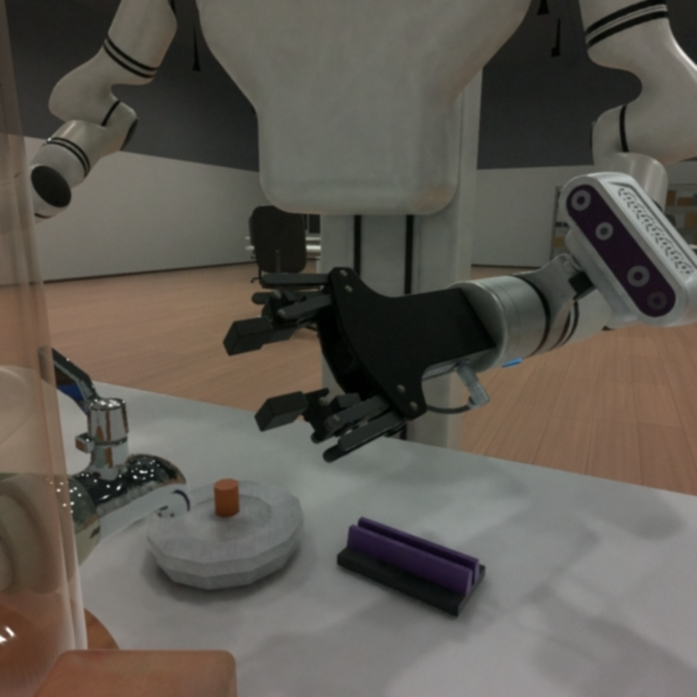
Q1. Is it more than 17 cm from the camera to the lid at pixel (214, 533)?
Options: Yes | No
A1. Yes

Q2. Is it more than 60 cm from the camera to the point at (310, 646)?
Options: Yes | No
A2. No

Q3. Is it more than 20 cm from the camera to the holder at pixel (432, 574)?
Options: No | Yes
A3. Yes

